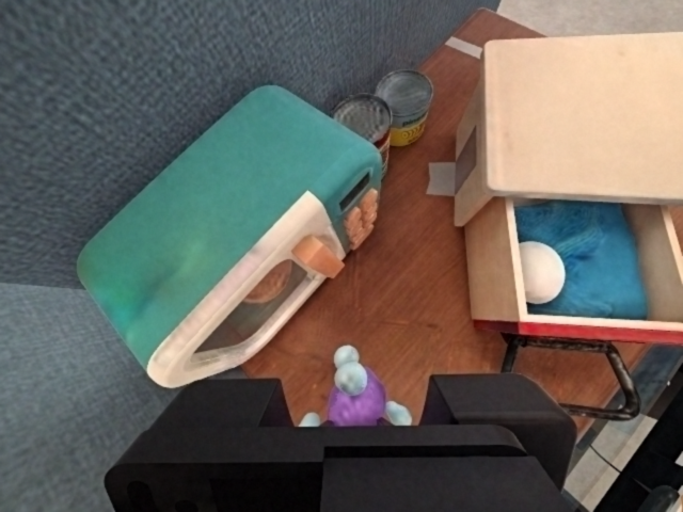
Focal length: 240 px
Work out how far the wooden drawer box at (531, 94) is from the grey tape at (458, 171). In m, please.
approx. 0.093 metres
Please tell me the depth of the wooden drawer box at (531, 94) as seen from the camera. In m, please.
approx. 0.196 metres
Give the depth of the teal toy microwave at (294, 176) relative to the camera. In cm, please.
approx. 15.1 centimetres
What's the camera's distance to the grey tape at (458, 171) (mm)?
approx. 281 millimetres
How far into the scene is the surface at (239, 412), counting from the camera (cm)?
approx. 4.1 centimetres
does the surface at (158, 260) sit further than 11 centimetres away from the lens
yep
